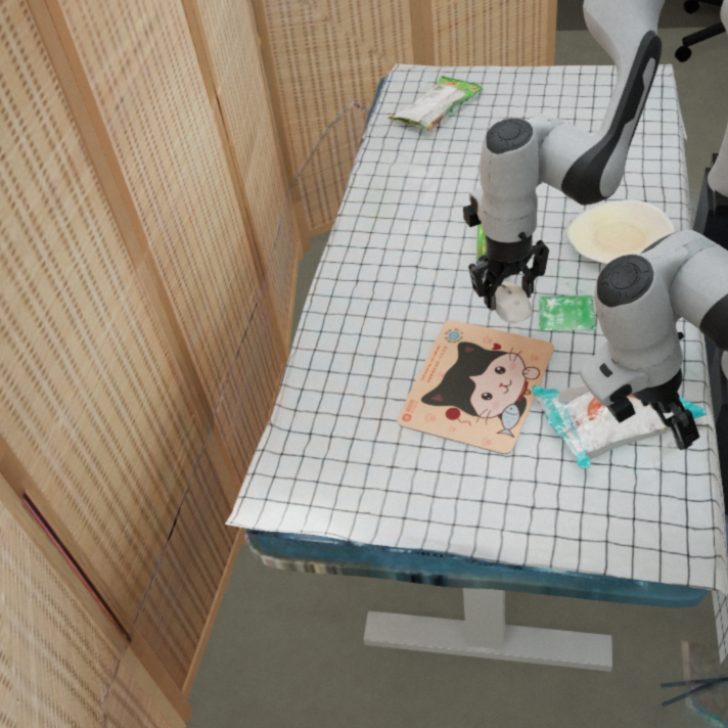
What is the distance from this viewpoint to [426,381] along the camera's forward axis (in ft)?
5.284

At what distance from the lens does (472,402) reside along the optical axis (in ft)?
5.146

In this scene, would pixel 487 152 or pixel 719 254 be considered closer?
pixel 719 254

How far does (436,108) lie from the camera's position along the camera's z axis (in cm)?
211.2

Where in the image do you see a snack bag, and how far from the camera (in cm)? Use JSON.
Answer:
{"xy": [455, 92], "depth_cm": 214.7}

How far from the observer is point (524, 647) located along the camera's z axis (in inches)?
78.29

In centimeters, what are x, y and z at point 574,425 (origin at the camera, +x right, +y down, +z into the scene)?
(34.1, 10.0, 148.5)

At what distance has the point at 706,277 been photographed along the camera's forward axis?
108.4 cm

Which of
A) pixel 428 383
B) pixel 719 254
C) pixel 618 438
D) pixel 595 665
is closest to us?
pixel 719 254

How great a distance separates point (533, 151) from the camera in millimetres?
1335

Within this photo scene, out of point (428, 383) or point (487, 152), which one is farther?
point (428, 383)

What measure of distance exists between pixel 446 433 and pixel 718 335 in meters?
0.557

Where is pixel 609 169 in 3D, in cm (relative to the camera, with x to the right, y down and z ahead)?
(36.0, -28.5, 133.7)

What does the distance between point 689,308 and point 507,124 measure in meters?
0.417

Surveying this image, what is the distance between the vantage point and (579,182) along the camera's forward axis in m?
1.342

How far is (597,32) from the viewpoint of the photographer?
1.342m

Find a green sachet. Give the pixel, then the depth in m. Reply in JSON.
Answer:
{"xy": [574, 308], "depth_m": 1.683}

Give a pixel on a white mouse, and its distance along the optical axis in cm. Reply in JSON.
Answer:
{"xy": [510, 309], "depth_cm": 155.3}

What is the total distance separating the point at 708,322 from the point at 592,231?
76.8cm

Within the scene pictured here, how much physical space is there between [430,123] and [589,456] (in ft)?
3.159
